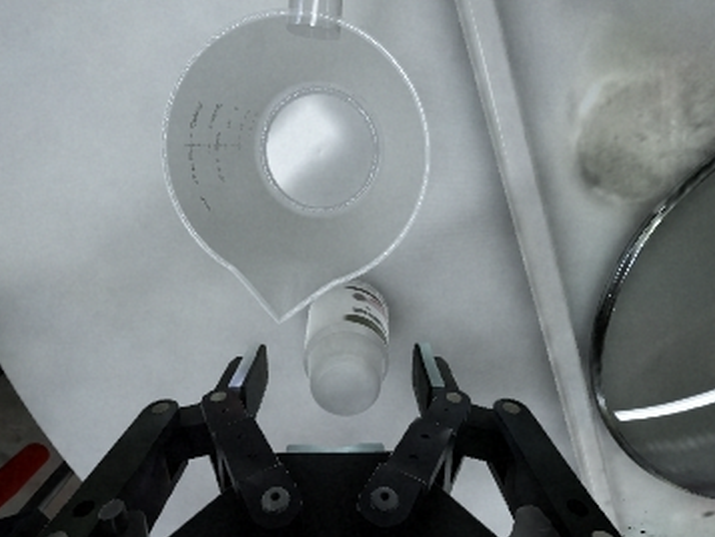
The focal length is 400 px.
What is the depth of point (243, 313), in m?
0.230
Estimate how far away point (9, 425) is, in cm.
118.5
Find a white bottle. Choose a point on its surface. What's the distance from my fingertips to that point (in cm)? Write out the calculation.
Where the fingertips would meet: pixel (340, 352), depth ≈ 19.5 cm
White bottle: pixel (353, 383), depth ≈ 16.1 cm
Ahead = object depth − fingertip depth = 16.1 − 19.5 = -3.4 cm
Right of the fingertips ≈ 0.6 cm
Down from the fingertips ≈ 0.6 cm
Straight-line distance = √(ahead² + right² + down²) = √((-3.4)² + 0.6² + 0.6²) = 3.5 cm
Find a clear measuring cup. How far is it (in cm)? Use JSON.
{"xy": [225, 169], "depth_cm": 16.5}
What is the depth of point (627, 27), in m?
0.178
